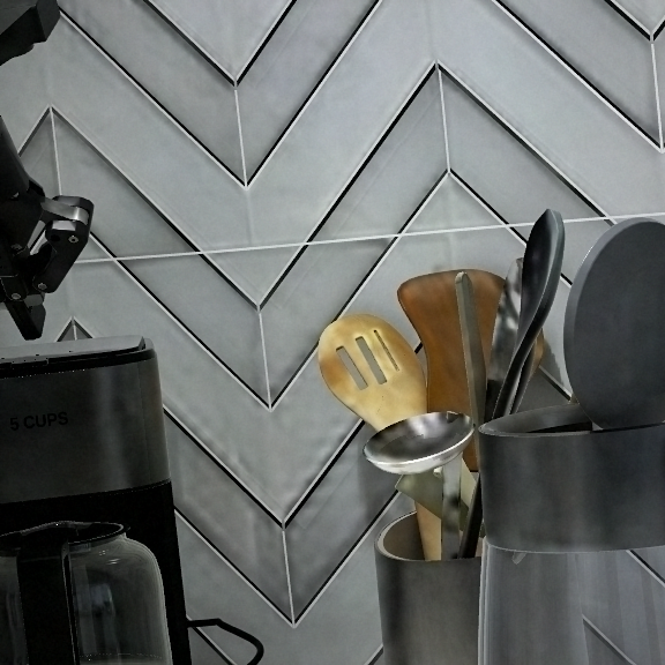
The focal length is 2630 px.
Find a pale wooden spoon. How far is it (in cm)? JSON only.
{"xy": [375, 405], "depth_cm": 163.2}
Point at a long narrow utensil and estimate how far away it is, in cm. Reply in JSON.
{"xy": [472, 370], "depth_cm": 135.6}
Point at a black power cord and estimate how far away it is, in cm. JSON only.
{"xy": [261, 648], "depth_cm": 172.3}
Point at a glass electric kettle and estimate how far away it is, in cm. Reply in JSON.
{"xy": [639, 542], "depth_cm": 113.2}
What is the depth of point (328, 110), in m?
1.715
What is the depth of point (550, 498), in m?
1.140
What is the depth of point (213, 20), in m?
1.746
